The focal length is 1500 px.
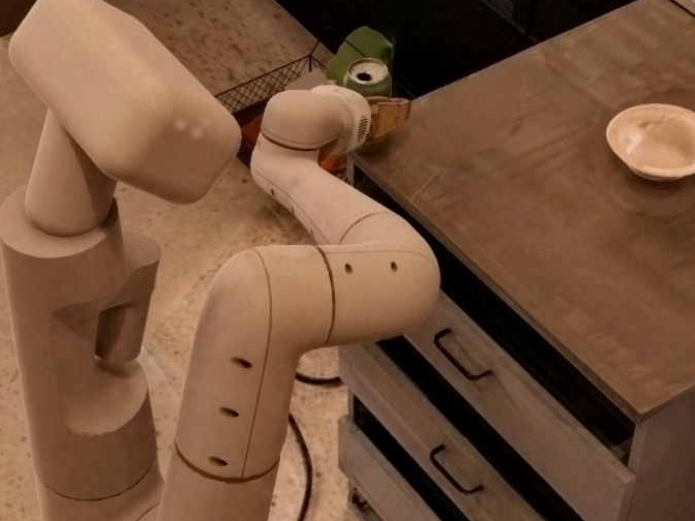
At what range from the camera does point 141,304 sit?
153.8 cm

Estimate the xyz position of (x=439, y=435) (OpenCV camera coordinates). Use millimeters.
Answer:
(136, 261, 2238)

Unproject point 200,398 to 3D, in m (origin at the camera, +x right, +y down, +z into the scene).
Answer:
(-0.146, 0.137, 1.479)

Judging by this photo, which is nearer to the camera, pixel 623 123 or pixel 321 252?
pixel 321 252

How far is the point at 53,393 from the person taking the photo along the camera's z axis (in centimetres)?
151.9

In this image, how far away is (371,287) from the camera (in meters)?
1.453

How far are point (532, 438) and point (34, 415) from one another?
0.722m

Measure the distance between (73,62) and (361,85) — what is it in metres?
0.715

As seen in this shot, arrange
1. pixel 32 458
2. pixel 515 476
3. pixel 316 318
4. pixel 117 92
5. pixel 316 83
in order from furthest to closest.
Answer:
1. pixel 316 83
2. pixel 515 476
3. pixel 32 458
4. pixel 316 318
5. pixel 117 92

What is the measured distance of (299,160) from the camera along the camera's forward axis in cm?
176.8

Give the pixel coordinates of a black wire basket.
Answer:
(251, 113)

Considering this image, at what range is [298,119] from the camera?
1763mm

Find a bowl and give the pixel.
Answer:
(665, 135)

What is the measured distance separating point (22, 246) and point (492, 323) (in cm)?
93.8

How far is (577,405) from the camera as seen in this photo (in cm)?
206.3

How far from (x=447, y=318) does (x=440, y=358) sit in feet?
0.296

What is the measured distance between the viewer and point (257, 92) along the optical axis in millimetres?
3507

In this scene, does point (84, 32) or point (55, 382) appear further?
point (55, 382)

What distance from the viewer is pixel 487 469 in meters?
2.170
